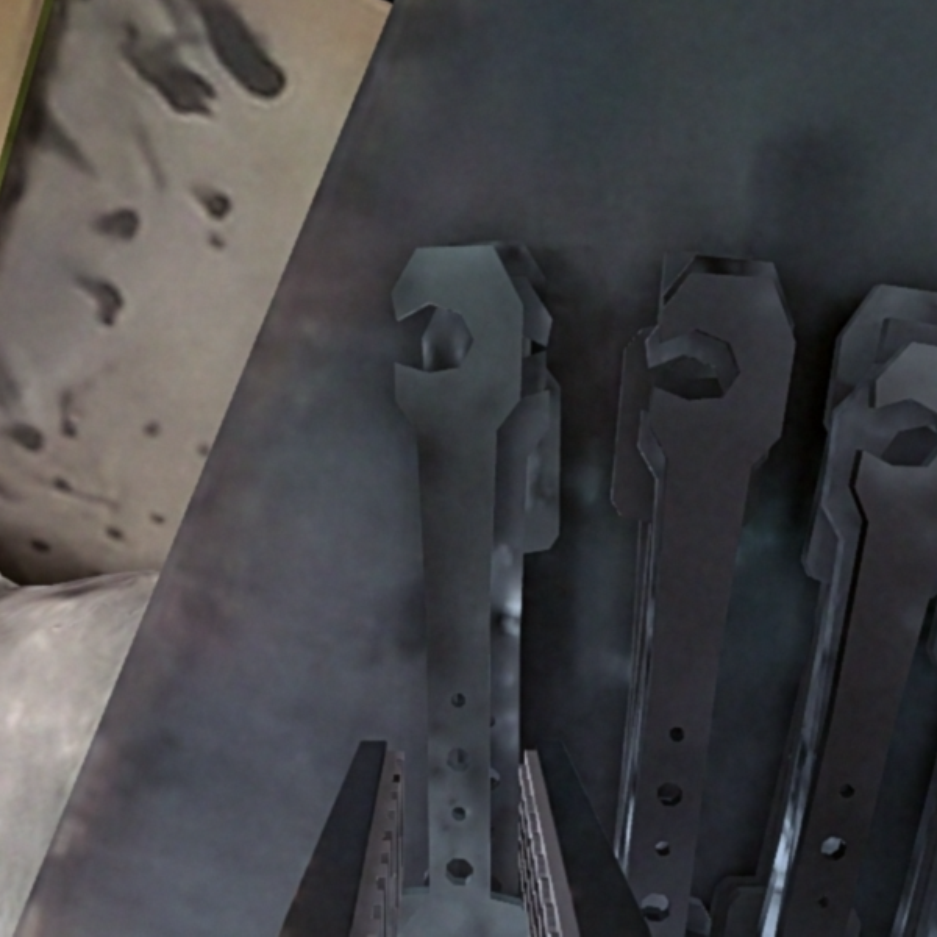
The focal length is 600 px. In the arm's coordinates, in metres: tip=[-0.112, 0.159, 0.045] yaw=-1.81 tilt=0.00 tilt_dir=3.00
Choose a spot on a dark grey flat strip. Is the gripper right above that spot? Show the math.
Dark grey flat strip: at (769, 908)
Spot straight below the gripper: (460, 757)
Error right in the image ≈ 0.064 m
Error up in the image ≈ -0.033 m
Image right, in the arm's axes = (cos(yaw), sin(yaw)) = (cos(-1.81), sin(-1.81)) = (-0.237, -0.972)
Image up, in the arm's axes = (-sin(yaw), cos(yaw)) = (0.972, -0.237)
Move = error right · image right + error up · image up = 0.064 · (-0.237, -0.972) + (-0.033) · (0.972, -0.237) = (-0.047, -0.054) m
New position = tip + move = (-0.112, 0.159) + (-0.047, -0.054) = (-0.159, 0.105) m
Distance to move = √((-0.047)² + (-0.054)²) = 0.072 m
Lined up (within 0.02 m)? 0.072 ≥ 0.02, so no
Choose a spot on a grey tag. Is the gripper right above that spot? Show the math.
Grey tag: at (453, 584)
Spot straight below the gripper: (460, 757)
Error right in the image ≈ -0.001 m
Error up in the image ≈ 0.036 m
Image right, in the arm's axes = (cos(yaw), sin(yaw)) = (cos(-1.81), sin(-1.81)) = (-0.237, -0.972)
Image up, in the arm's axes = (-sin(yaw), cos(yaw)) = (0.972, -0.237)
Move = error right · image right + error up · image up = -0.001 · (-0.237, -0.972) + 0.036 · (0.972, -0.237) = (0.035, -0.008) m
New position = tip + move = (-0.112, 0.159) + (0.035, -0.008) = (-0.077, 0.151) m
Distance to move = √(0.035² + (-0.008)²) = 0.036 m
Lined up (within 0.02 m)? 0.036 ≥ 0.02, so no
